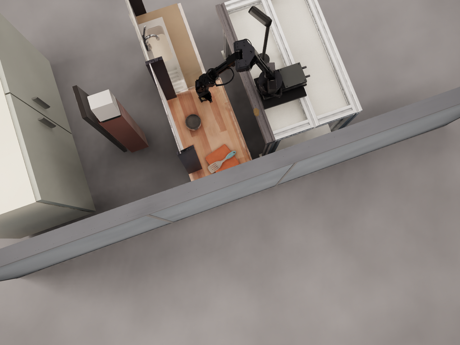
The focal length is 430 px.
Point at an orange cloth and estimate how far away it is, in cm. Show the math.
Position in the image: (219, 152)
Opposite edges: (208, 162), (228, 148)
Size in the image = √((228 - 208)² + (162 - 148)²) = 24 px
True size ≈ 10.8 cm
Distance from the camera = focal length × true size / size in the image = 430 × 10.8 / 24 = 193.5 cm
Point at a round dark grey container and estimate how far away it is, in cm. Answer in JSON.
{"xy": [190, 121], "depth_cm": 183.1}
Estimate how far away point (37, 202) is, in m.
1.627
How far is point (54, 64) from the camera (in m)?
2.455
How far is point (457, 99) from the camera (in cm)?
162.2
